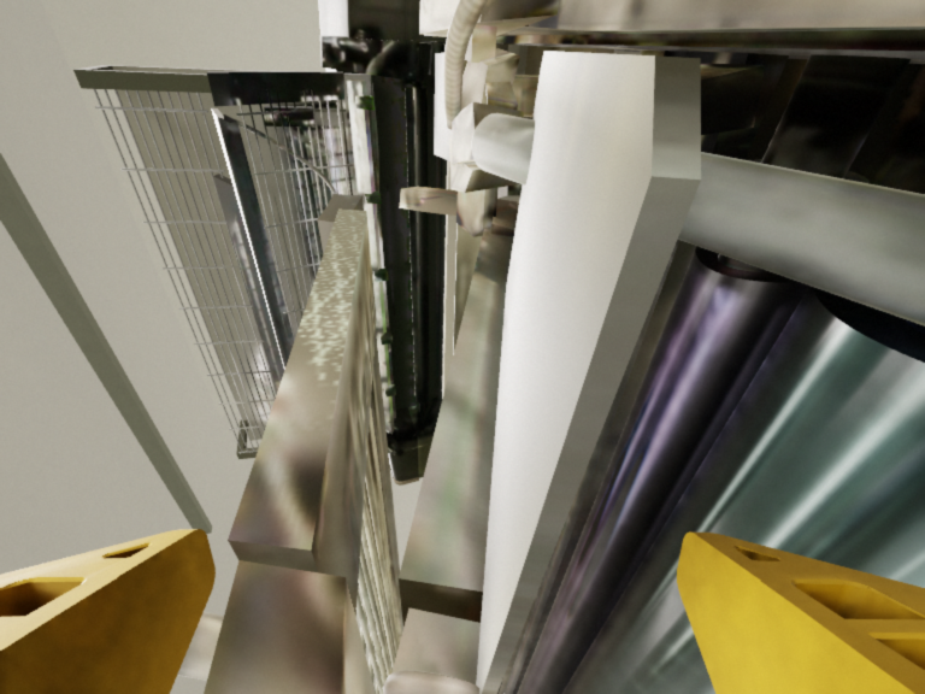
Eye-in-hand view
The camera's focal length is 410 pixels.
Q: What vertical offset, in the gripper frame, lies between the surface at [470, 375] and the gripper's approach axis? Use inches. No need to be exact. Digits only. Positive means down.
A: -1
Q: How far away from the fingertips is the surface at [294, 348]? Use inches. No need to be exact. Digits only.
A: 3
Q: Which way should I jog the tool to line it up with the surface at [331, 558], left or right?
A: left
